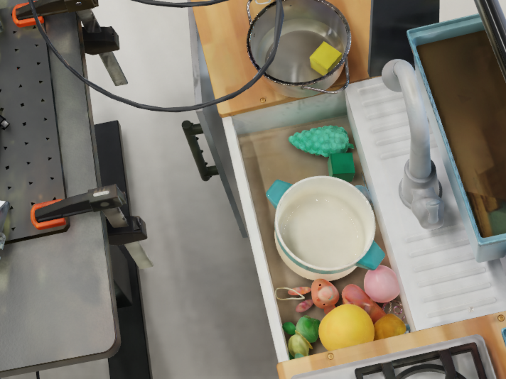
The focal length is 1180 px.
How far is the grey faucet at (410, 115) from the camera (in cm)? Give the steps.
Actual size ≈ 14.3 cm
Edges: (393, 59), (428, 175)
Size in the image = √((428 − 393)² + (175 − 59)²) = 121 px
Distance = focal length × actual size ÷ size in the image = 1180 × 14.3 ÷ 121 = 139.5 cm
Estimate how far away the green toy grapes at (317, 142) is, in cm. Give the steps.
Actual size ≈ 7.1 cm
Edges: (295, 147), (348, 136)
Size in the image = √((348 − 295)² + (147 − 136)²) = 54 px
Distance = focal length × actual size ÷ size in the image = 1180 × 7.1 ÷ 54 = 155.1 cm
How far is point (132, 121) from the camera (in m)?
2.167
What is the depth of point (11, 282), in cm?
131.4
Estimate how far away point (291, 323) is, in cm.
142.3
